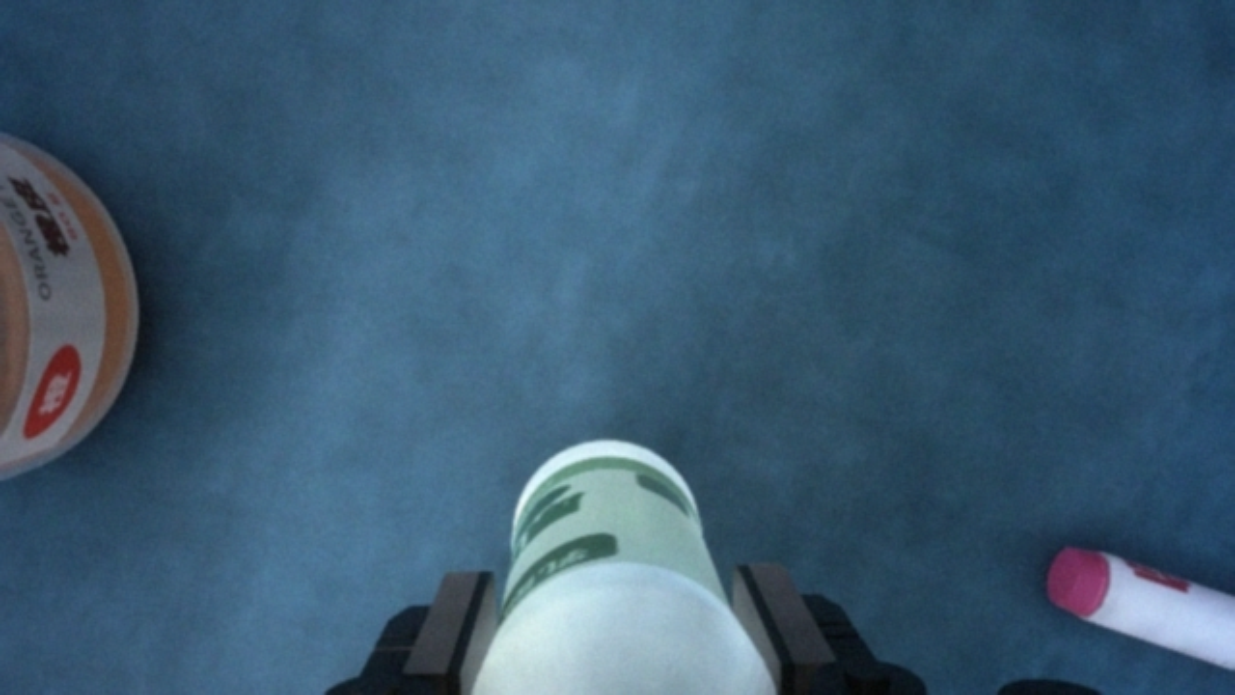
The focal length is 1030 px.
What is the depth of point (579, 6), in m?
0.231
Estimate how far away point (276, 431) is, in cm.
24.1
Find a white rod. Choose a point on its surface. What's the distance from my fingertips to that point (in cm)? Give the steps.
Where the fingertips would meet: pixel (616, 646), depth ≈ 15.0 cm
White rod: pixel (1085, 572), depth ≈ 22.9 cm
Ahead = object depth − fingertip depth = 22.9 − 15.0 = 7.9 cm
Right of the fingertips ≈ 10.4 cm
Down from the fingertips ≈ 0.7 cm
Distance = √(ahead² + right² + down²) = √(7.9² + 10.4² + 0.7²) = 13.1 cm
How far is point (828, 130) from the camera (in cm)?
23.4
